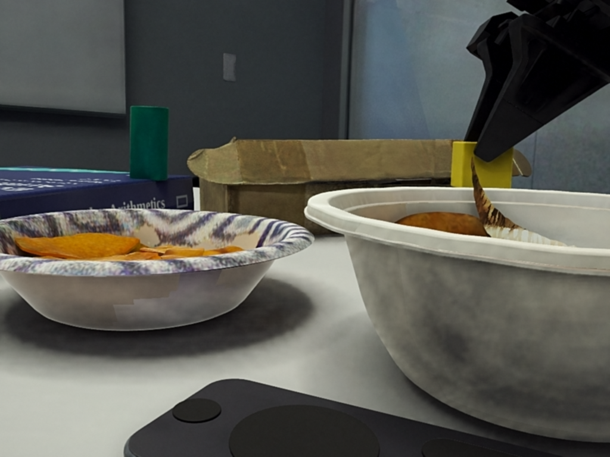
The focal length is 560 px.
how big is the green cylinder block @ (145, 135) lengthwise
5.7 centimeters

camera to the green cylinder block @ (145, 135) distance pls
44.0 centimeters

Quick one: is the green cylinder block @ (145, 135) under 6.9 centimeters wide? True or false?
True

